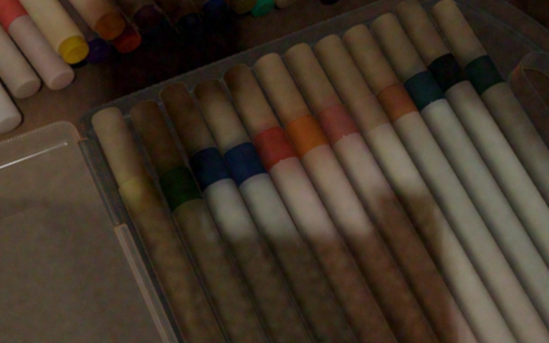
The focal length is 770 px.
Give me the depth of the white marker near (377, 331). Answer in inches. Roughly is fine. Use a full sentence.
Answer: Seen from the camera, the white marker near (377, 331) lies at a depth of 9in.
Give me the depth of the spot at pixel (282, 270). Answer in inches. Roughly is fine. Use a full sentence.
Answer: Seen from the camera, the spot at pixel (282, 270) lies at a depth of 9in.
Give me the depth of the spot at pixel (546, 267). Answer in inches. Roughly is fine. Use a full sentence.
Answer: Seen from the camera, the spot at pixel (546, 267) lies at a depth of 9in.
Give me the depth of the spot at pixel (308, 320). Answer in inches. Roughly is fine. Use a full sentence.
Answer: Seen from the camera, the spot at pixel (308, 320) lies at a depth of 9in.
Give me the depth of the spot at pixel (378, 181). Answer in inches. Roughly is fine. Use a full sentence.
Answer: Seen from the camera, the spot at pixel (378, 181) lies at a depth of 10in.
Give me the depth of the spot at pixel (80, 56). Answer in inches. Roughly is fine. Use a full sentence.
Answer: Seen from the camera, the spot at pixel (80, 56) lies at a depth of 10in.
